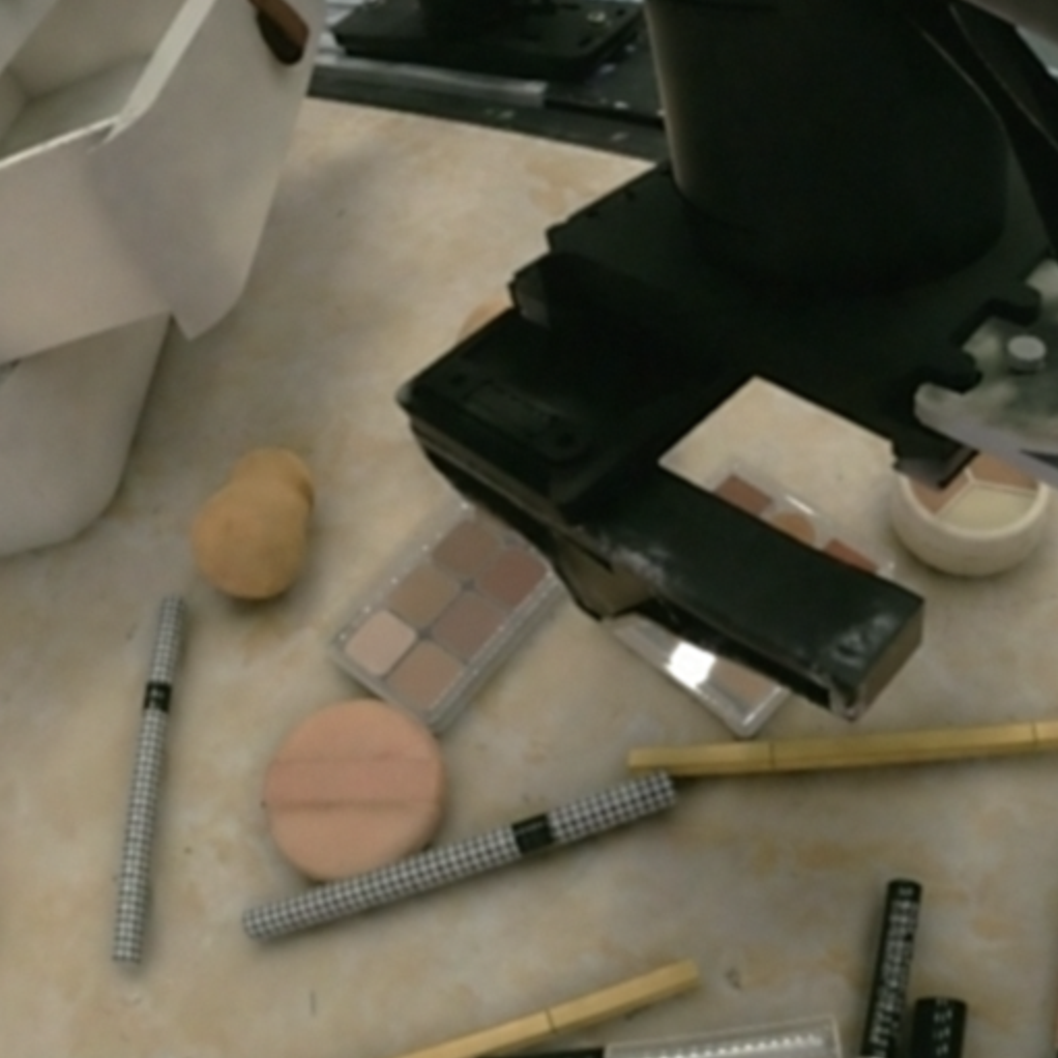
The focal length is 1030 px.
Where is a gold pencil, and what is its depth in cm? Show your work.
Position in the image: (926, 744)
Edge pixels: (771, 755), (1035, 736)
Apparent size = sqrt((1035 - 771)^2 + (755 - 736)^2) = 265 px
Actual size: about 7.4 cm
Depth = focal length * actual size / apparent size = 1030 * 7.4 / 265 = 28.8 cm
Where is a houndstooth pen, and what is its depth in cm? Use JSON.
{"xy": [398, 878], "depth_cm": 26.7}
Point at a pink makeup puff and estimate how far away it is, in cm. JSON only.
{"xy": [392, 791], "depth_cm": 28.1}
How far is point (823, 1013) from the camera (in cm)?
24.4
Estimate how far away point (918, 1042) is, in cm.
22.6
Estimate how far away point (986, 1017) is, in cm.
23.7
